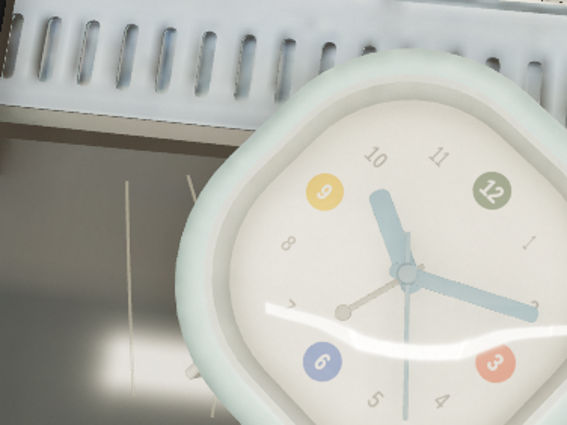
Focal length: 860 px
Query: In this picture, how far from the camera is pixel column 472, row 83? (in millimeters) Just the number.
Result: 179
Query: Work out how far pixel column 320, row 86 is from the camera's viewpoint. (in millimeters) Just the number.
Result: 185
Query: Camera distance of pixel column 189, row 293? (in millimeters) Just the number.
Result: 184
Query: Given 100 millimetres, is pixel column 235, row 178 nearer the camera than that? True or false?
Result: False
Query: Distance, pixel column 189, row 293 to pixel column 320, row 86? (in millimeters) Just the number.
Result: 52
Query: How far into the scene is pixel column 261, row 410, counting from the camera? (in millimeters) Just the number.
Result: 177
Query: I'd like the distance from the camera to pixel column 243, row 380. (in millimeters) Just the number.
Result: 179
